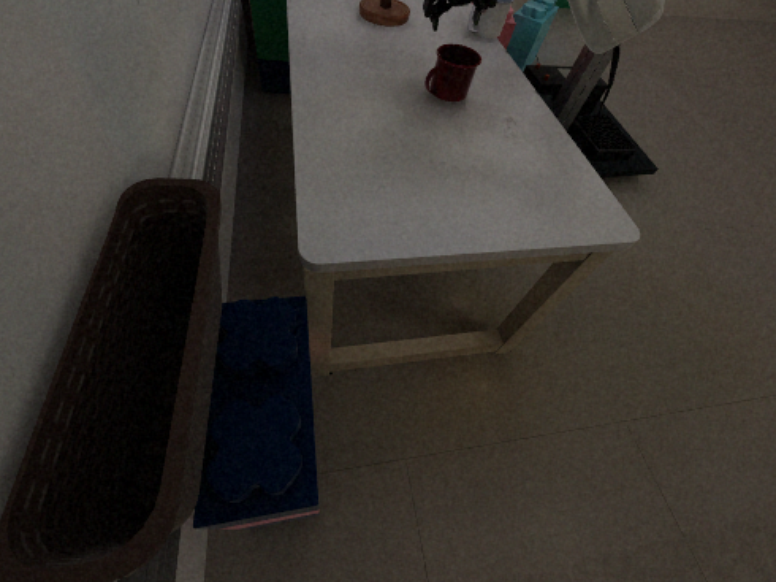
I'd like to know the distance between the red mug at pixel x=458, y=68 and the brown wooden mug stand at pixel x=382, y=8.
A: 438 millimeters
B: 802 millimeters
A
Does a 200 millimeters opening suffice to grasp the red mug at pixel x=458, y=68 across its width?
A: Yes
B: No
A
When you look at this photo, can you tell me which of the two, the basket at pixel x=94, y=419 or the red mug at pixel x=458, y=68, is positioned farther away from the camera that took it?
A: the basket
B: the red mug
B
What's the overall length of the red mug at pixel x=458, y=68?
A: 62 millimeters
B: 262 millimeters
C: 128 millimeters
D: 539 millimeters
C
